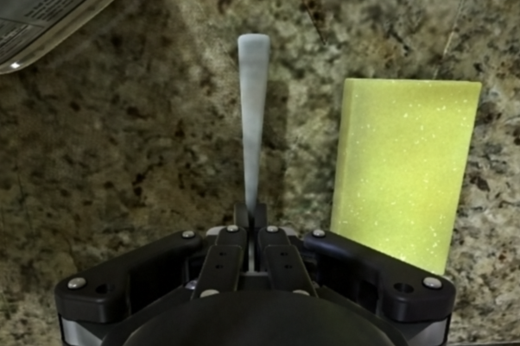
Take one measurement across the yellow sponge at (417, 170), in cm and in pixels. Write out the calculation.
Real size ≈ 7.1 cm
Edge pixels: (337, 154), (462, 179)
Apparent size = √((462 - 337)² + (179 - 154)²) = 127 px
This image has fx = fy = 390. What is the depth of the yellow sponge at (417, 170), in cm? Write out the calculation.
Depth = focal length × real size / apparent size = 390 × 7.1 / 127 = 21.8 cm
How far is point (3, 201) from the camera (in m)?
0.241
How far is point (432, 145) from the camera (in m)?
0.213
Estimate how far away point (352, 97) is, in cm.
20.5
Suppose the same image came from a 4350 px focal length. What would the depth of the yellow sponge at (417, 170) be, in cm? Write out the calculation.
Depth = focal length × real size / apparent size = 4350 × 7.1 / 127 = 243.2 cm
